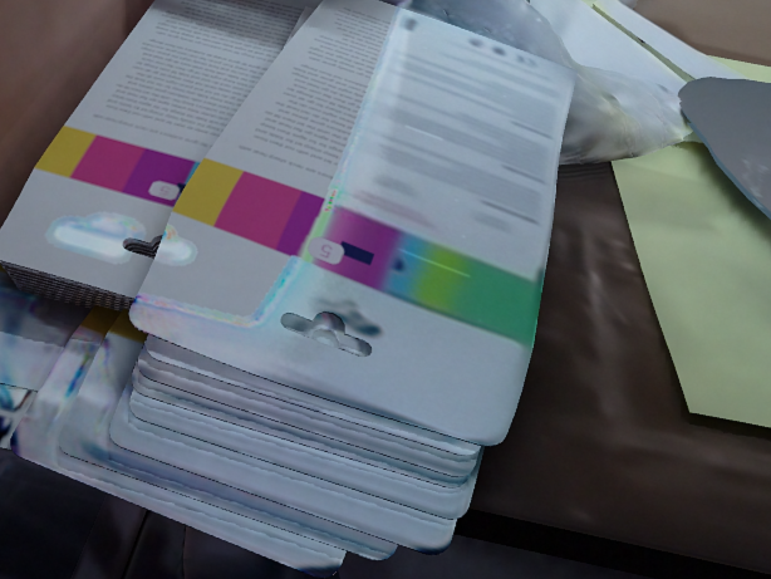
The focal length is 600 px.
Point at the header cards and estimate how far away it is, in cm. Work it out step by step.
Pixel: (338, 187)
Edges: (208, 151), (546, 265)
Size in pixels = √((546 − 208)² + (265 − 151)²) = 357 px
True size ≈ 14.9 cm
Distance = focal length × true size / size in pixels = 600 × 14.9 / 357 = 25.0 cm
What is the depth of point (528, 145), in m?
0.29
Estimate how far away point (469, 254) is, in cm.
24.5
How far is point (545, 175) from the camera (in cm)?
28.0
